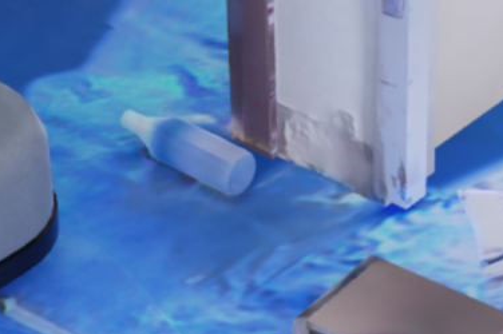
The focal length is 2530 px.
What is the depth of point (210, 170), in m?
3.959
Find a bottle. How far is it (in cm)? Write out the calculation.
Position in the image: (179, 150)
Opposite edges: (176, 168), (197, 127)
Apparent span = sqrt((197 - 176)^2 + (168 - 127)^2) = 46 px
Actual span ≈ 7.4 cm
Depth = focal length * actual span / apparent span = 2530 * 7.4 / 46 = 407.0 cm
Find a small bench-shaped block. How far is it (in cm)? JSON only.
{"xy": [454, 327], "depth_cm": 347.8}
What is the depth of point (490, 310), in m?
3.507
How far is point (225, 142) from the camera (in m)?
3.978
